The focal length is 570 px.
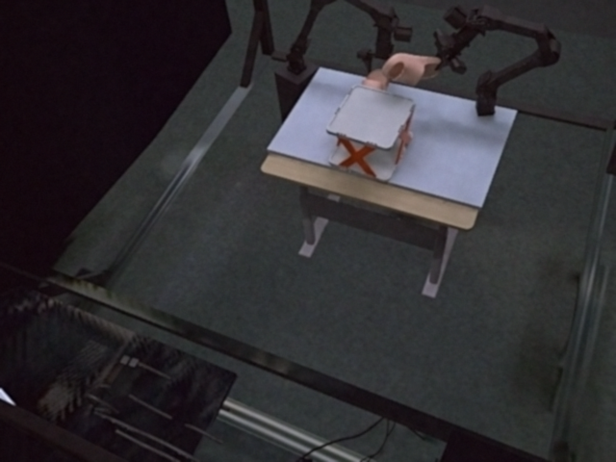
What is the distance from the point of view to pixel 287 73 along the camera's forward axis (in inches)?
95.62

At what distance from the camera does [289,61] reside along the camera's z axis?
2360 mm

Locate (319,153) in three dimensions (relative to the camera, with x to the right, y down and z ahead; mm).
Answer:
(41, -290, 2141)

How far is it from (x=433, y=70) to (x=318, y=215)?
759 mm

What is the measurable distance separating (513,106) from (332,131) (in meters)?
1.52

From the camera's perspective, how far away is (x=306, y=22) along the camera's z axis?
7.252 feet

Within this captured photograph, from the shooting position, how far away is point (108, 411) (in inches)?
55.42

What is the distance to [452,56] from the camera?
1998 millimetres

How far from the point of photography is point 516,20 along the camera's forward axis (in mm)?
1865

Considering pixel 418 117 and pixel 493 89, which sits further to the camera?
pixel 418 117

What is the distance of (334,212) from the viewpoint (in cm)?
237.8

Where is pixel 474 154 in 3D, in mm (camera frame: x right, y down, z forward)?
(603, -278, 2075)

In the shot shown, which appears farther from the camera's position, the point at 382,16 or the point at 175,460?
the point at 382,16

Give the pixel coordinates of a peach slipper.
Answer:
(418, 69)

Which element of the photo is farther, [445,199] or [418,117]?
[418,117]

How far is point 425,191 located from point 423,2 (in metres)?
2.21

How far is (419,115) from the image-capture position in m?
2.22

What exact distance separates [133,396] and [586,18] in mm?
3404
